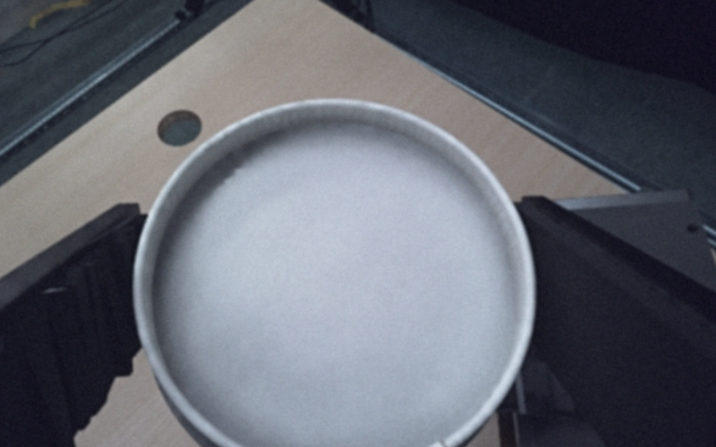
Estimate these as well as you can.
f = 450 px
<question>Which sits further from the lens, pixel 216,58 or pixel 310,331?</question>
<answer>pixel 216,58</answer>
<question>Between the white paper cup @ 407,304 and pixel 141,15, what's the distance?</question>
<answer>186.2 centimetres</answer>
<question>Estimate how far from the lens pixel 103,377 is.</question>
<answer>6.0 centimetres</answer>
